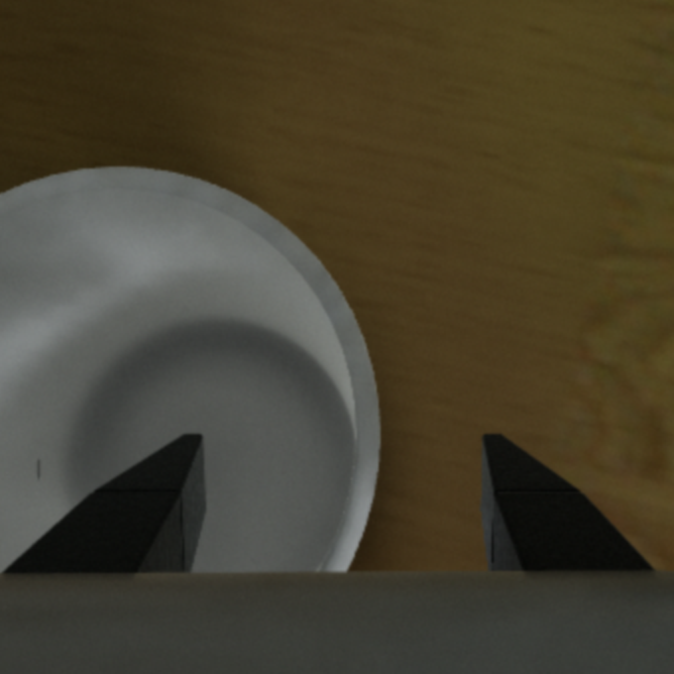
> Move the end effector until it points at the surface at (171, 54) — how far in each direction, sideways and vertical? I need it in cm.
left by 4.4, then up by 4.5
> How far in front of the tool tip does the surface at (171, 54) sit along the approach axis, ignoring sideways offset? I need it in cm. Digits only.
12.5
